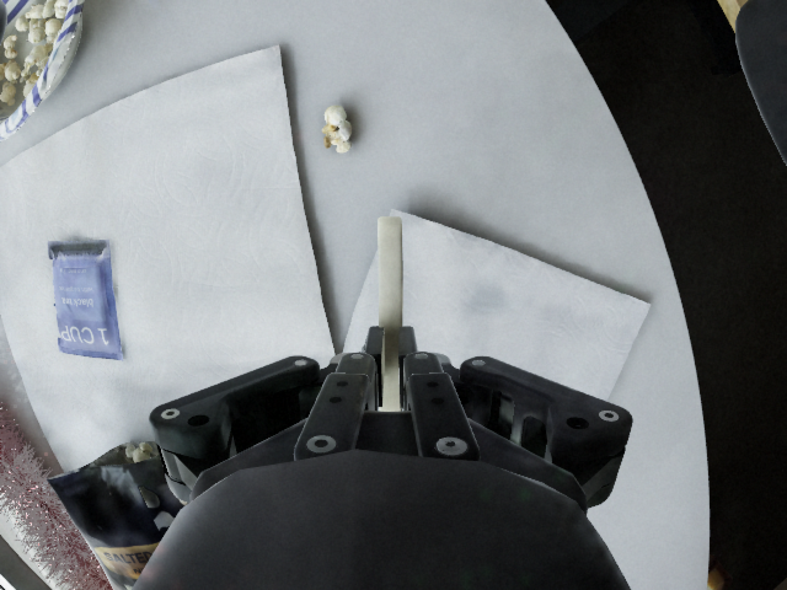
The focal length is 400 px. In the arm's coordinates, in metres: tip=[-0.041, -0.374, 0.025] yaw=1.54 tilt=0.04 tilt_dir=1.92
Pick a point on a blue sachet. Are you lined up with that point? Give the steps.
Blue sachet: at (98, 334)
Going straight down, the gripper lands at: (388, 315)
Gap right in the picture ≈ -0.196 m
Gap up in the picture ≈ -0.013 m
Picture right, in the arm's axes = (cos(yaw), sin(yaw)) = (cos(1.54), sin(1.54)) = (0.031, 1.000)
Picture up, in the arm's axes = (-sin(yaw), cos(yaw)) = (-1.000, 0.031)
Move = gap right · picture right + gap up · picture up = -0.196 · (0.031, 1.000) + (-0.013) · (-1.000, 0.031) = (0.007, -0.196) m
Target = tip + move = (-0.041, -0.374) + (0.007, -0.196) = (-0.034, -0.570) m
Distance to move = √(0.007² + (-0.196)²) = 0.196 m
Lined up (within 0.02 m)? 0.196 ≥ 0.02, so no
